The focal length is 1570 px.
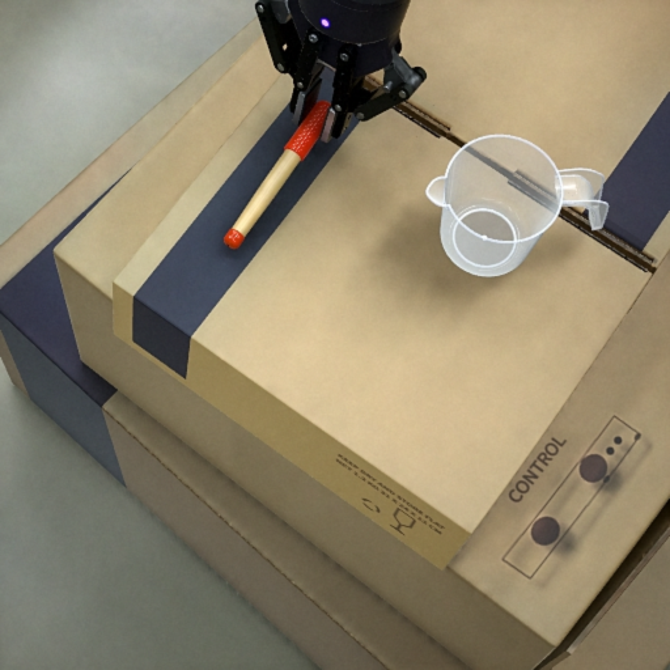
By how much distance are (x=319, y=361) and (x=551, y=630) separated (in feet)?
0.889

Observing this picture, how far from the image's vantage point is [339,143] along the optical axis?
1.185m

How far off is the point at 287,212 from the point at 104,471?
29.19 inches

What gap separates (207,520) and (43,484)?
13.76 inches

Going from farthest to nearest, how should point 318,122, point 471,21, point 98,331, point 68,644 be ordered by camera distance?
point 68,644 → point 98,331 → point 471,21 → point 318,122

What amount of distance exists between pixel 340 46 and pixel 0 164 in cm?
96.0

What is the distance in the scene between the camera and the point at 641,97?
1222 mm

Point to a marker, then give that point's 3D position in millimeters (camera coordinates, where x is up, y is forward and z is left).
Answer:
[282, 166], at (123, 1148, 39)

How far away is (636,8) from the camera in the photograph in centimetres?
124.6

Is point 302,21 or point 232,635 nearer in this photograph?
point 302,21

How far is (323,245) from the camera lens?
115.5 centimetres

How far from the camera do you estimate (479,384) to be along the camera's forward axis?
1.125 meters

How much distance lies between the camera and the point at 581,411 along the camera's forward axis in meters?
1.244

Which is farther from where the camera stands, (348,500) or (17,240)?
(17,240)

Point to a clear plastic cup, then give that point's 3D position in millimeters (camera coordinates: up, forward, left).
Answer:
(491,230), at (77, 1167, -116)

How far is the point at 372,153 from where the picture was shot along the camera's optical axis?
46.60 inches

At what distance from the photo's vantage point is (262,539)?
1457 millimetres

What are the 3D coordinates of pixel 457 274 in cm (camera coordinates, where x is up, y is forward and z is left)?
(4.5, 115.4, -9.0)

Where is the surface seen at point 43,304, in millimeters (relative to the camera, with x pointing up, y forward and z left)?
(30, 1525, 282)
